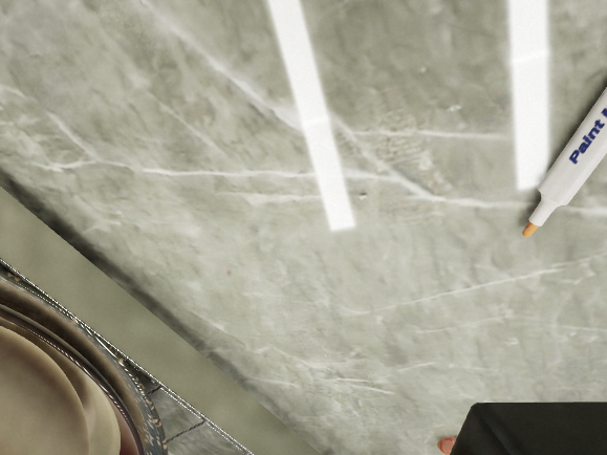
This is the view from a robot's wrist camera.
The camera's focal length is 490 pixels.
Of the spot at (550, 336) and the spot at (341, 45), the camera is closer to the spot at (341, 45).
The estimated distance from the spot at (403, 437) to the spot at (283, 434) is 7.9 cm.
Of the spot at (45, 348) and the spot at (248, 88), the shallower in depth is the spot at (248, 88).
From the viewpoint of this photo, the spot at (403, 437) is 31.7 cm away.
distance from the spot at (45, 348) to the spot at (583, 68) is roughly 27.0 cm
Going straight from the spot at (248, 88) to the spot at (550, 336) covers 19.2 cm.
